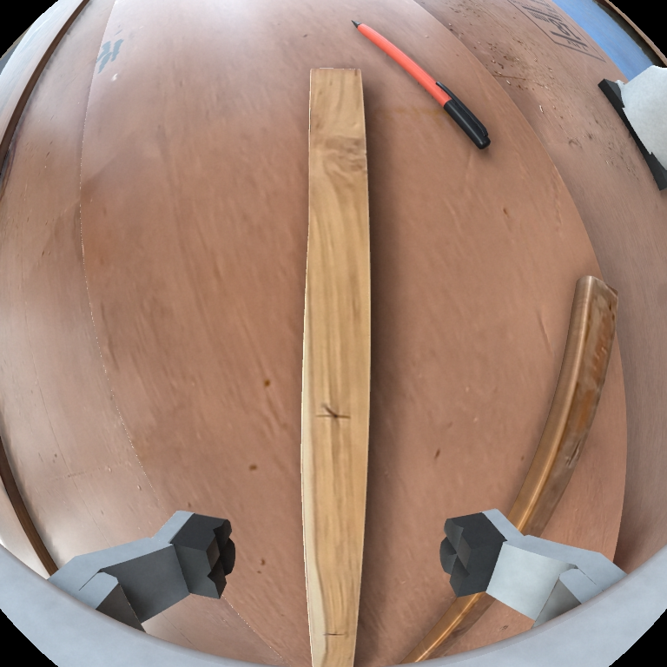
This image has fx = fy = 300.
What side-to-side motion aligns the claw with the hammer at (551, 474), in mm? Tell me briefly. -> Maybe 113 mm right.
The writing implement at (449, 99) within 100 mm of the fingers' ends? Yes or no? -> no
Looking down from my wrist, is the surface at (626, 339) off to my left? Yes or no? -> no
